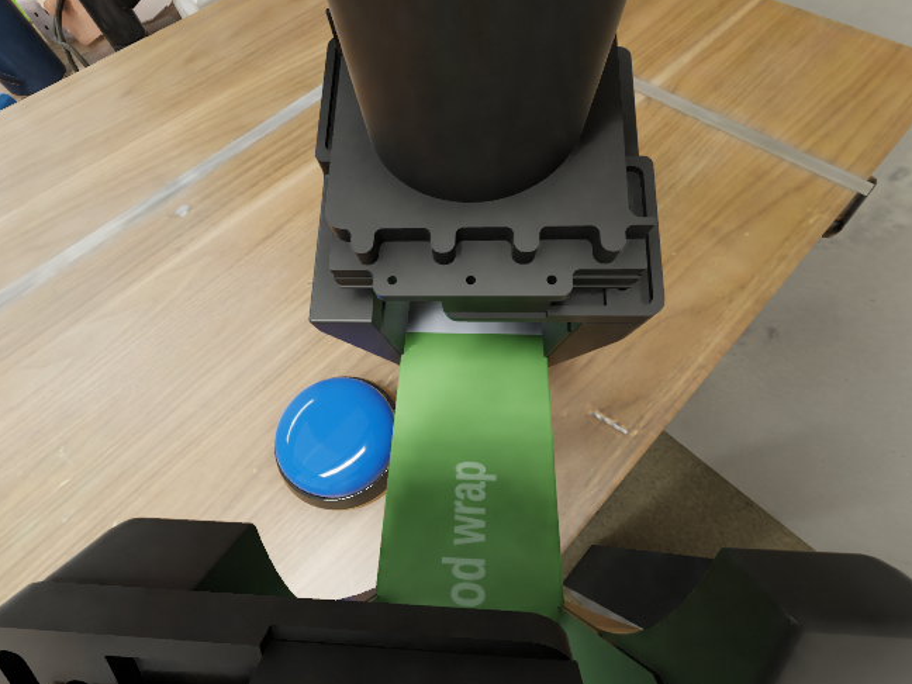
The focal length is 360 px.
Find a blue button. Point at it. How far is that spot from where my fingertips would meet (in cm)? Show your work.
Where the fingertips would meet: at (463, 592), depth ≈ 14.4 cm
Blue button: at (321, 435), depth ≈ 20.9 cm
Ahead = object depth - fingertip depth = 20.9 - 14.4 = 6.5 cm
Right of the fingertips ≈ -7.9 cm
Down from the fingertips ≈ -5.5 cm
Distance = √(ahead² + right² + down²) = √(6.5² + (-7.9)² + (-5.5)²) = 11.6 cm
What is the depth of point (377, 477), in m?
0.218
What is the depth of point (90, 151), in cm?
37.3
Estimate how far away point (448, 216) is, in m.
0.088
